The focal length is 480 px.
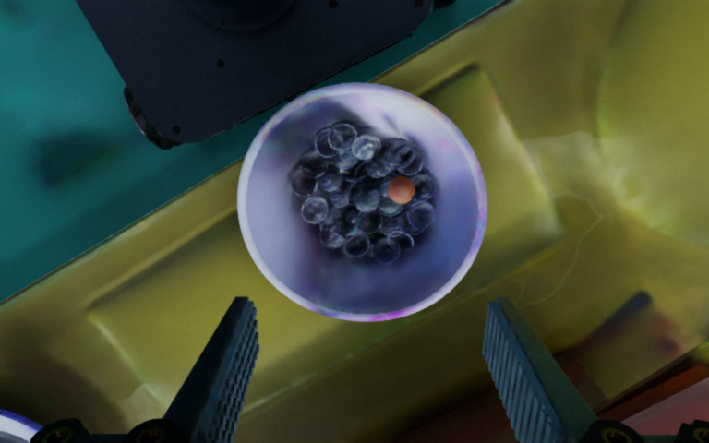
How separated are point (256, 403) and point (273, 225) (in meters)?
0.143

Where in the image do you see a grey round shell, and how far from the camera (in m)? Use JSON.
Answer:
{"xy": [366, 143], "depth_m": 0.263}

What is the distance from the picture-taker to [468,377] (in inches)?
12.71

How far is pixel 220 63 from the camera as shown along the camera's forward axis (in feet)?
2.339

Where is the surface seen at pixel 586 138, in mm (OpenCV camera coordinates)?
(135, -48, 277)

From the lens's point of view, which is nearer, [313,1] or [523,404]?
[523,404]

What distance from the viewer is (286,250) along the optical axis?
26.6cm

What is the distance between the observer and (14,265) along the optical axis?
1.104 m

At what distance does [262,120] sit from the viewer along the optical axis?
1008 mm

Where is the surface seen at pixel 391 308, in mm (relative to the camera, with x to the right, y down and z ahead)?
(20, 48, 261)

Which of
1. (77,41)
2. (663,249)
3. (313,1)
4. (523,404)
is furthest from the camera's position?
(77,41)

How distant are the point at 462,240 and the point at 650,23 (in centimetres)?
15.7

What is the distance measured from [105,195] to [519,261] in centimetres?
100.4

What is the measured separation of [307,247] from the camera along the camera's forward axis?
27.6cm

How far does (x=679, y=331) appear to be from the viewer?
12.29 inches

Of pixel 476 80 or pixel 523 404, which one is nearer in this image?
pixel 523 404

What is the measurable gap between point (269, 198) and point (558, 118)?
0.171 metres

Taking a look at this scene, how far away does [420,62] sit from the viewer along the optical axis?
265 millimetres
